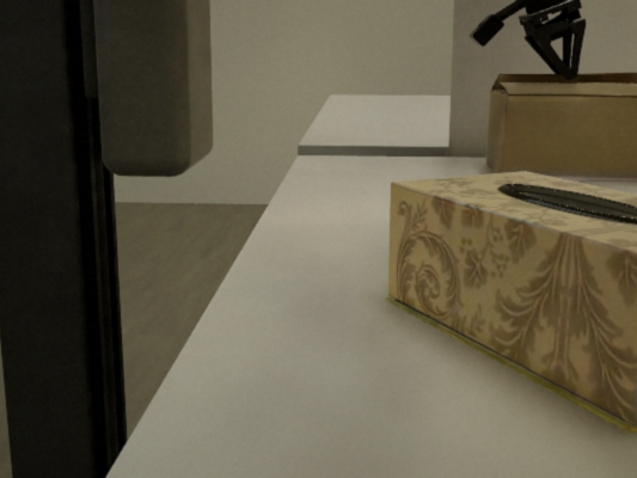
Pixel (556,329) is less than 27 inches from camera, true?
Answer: Yes
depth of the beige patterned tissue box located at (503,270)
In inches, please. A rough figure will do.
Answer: 19
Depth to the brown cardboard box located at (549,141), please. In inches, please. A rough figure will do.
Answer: 44
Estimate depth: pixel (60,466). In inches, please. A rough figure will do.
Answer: 38
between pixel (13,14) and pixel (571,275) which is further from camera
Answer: pixel (13,14)
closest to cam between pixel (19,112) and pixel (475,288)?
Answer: pixel (475,288)
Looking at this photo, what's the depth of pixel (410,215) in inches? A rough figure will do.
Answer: 22
